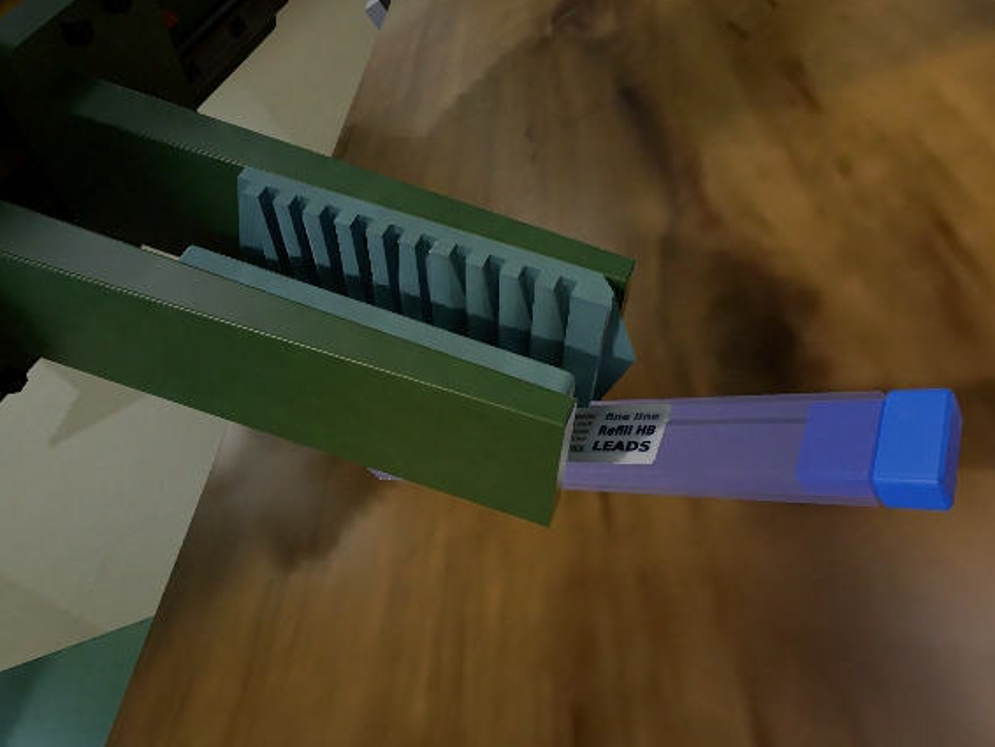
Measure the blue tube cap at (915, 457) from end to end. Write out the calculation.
Physical span ≈ 1.1 cm
Edges: (910, 507), (922, 390)
Span in the image = √((922 − 910)² + (507 − 390)²) = 118 px
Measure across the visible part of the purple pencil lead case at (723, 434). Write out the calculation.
Physical span ≈ 1.1 cm
Edges: (722, 497), (725, 397)
Span in the image = √((725 − 722)² + (497 − 397)²) = 100 px
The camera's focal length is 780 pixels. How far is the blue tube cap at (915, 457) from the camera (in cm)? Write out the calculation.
Distance from the camera = focal length × physical span ÷ span in the image = 780 × 1.1 ÷ 118 = 7.3 cm
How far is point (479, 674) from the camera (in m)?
0.118
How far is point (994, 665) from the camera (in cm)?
8.2
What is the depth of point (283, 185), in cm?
9.1
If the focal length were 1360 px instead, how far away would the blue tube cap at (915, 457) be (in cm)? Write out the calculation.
Distance from the camera = focal length × physical span ÷ span in the image = 1360 × 1.1 ÷ 118 = 12.7 cm
